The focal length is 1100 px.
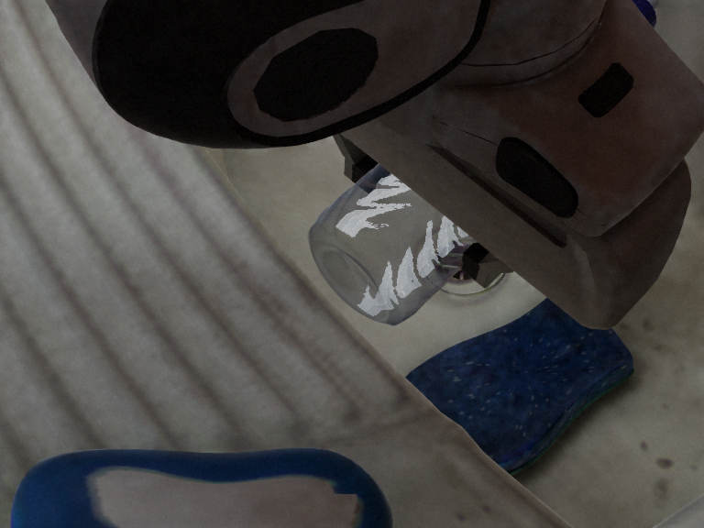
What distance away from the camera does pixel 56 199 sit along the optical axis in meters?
0.438

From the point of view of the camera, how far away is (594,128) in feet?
1.135

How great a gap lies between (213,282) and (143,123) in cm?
16.4

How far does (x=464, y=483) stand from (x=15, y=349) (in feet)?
0.536

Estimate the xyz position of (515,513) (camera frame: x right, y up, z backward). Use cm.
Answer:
(5.7, -8.7, -38.3)

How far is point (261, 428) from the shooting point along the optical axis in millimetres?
382

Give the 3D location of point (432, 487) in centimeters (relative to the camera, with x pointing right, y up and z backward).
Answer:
(2.8, -7.8, -38.6)

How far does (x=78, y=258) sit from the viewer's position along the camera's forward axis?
0.419 meters

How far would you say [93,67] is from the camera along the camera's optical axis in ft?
0.850

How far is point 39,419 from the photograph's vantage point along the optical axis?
1.175 ft

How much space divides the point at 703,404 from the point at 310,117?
0.387 meters

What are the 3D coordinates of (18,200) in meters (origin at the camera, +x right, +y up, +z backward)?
(-0.132, 0.025, -0.436)

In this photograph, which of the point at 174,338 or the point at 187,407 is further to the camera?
the point at 174,338

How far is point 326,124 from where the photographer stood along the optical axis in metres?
0.284

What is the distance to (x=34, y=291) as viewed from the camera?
15.71 inches

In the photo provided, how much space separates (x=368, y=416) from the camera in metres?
0.401

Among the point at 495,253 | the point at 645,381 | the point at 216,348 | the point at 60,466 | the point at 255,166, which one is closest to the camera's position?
the point at 60,466

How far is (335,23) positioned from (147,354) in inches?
7.07

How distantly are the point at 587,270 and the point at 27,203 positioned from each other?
0.219 m

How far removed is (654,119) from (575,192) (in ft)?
0.121

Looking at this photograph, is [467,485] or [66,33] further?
[467,485]

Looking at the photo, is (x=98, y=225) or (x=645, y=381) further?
(x=645, y=381)

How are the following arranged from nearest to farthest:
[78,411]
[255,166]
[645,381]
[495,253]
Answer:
[78,411] < [495,253] < [645,381] < [255,166]
